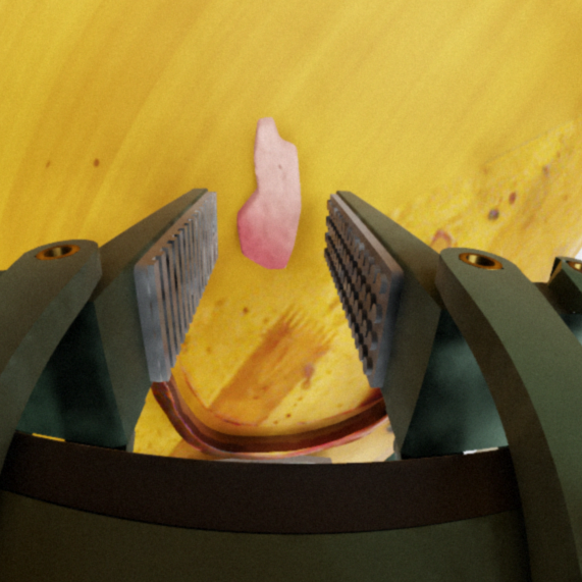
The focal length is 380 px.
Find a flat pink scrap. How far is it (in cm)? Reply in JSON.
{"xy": [278, 182], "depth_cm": 13.9}
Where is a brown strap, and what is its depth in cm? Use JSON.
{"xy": [280, 450], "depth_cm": 18.9}
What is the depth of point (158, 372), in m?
0.063
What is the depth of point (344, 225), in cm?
8.6
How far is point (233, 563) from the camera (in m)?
0.015
